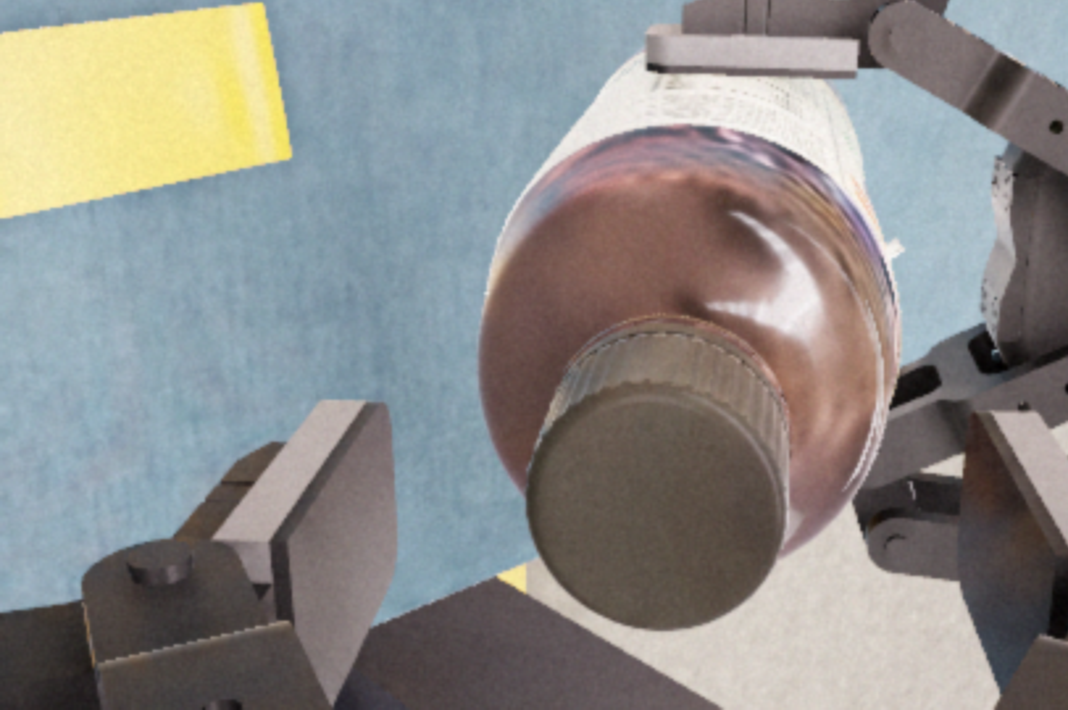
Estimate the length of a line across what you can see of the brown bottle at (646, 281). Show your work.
Actual size ~ 5.7 cm
Opposite edges: (497, 244), (902, 345)
Apparent size = sqrt((902 - 497)**2 + (345 - 244)**2) = 417 px
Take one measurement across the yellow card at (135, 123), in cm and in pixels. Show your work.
Actual size ~ 4.5 cm
Opposite edges: (116, 18), (147, 189)
Apparent size = sqrt((147 - 116)**2 + (189 - 18)**2) = 174 px
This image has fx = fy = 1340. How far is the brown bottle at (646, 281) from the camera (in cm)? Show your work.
Distance from the camera = focal length * actual size / apparent size = 1340 * 5.7 / 417 = 18.3 cm
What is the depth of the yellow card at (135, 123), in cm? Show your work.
Distance from the camera = focal length * actual size / apparent size = 1340 * 4.5 / 174 = 34.7 cm
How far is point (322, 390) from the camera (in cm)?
42.2
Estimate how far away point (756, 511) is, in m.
0.144
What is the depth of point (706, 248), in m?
0.168
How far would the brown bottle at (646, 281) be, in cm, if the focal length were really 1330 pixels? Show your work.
Distance from the camera = focal length * actual size / apparent size = 1330 * 5.7 / 417 = 18.2 cm
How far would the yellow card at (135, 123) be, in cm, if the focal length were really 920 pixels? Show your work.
Distance from the camera = focal length * actual size / apparent size = 920 * 4.5 / 174 = 23.8 cm
